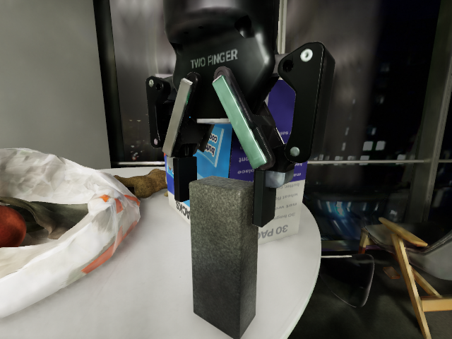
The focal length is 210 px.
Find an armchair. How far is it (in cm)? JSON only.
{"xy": [431, 253], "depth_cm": 131.3}
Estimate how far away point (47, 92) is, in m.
1.178
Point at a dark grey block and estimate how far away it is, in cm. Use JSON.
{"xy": [217, 280], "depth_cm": 17.2}
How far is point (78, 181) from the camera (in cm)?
46.3
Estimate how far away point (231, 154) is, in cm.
26.6
